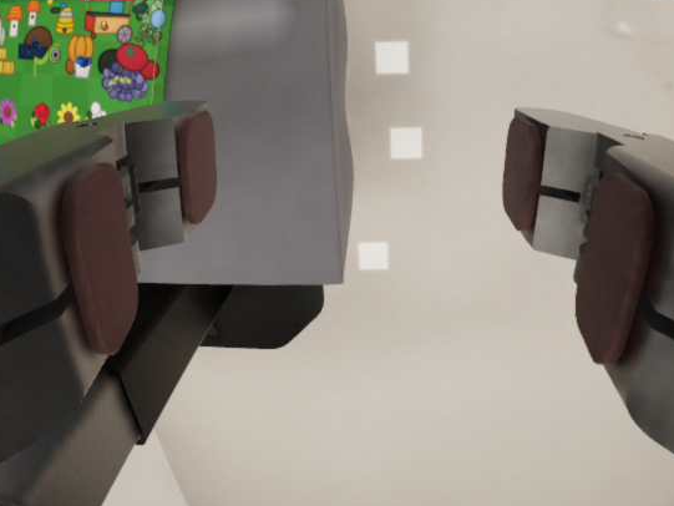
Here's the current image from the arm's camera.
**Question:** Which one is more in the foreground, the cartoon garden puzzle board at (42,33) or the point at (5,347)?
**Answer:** point at (5,347)

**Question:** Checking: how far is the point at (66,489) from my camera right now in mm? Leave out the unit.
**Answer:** 413

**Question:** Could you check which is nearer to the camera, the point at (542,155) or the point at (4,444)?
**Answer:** point at (4,444)

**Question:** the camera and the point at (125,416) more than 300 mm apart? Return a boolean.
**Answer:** True

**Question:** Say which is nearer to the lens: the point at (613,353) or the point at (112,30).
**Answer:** point at (613,353)

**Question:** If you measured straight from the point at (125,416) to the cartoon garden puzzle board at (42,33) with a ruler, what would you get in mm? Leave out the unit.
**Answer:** 484

